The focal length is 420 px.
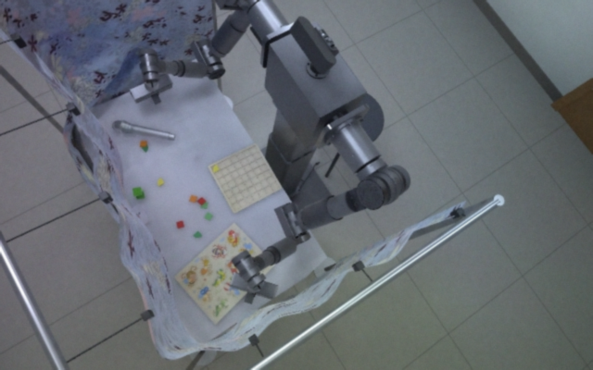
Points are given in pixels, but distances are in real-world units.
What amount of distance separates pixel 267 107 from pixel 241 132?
2.942 ft

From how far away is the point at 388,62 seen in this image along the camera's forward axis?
2826 mm

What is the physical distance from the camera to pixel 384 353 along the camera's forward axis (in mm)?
2314

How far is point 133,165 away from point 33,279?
1050 mm

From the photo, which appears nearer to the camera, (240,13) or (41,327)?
(41,327)

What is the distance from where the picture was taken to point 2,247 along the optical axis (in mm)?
666

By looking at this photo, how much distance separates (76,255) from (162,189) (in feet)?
3.086

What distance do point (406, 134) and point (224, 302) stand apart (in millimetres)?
1668

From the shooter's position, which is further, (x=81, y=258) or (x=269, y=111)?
(x=269, y=111)

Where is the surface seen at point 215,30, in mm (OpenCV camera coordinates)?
(-355, -676, 1853)

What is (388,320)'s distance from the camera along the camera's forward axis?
7.759ft

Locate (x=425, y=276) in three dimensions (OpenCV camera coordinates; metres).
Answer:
(0.752, 0.531, 2.462)

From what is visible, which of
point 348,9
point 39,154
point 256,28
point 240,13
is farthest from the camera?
point 348,9

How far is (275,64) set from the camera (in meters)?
1.279

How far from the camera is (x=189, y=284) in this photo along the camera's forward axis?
156.8 centimetres

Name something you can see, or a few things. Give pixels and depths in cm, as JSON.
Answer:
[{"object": "wooden grid board", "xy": [250, 166], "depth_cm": 172.3}, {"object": "silver microphone", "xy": [158, 133], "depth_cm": 167.8}, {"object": "wooden puzzle board", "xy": [210, 304], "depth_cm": 155.8}]

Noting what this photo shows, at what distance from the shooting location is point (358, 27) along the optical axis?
2.871m

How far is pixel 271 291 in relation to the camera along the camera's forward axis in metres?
1.357
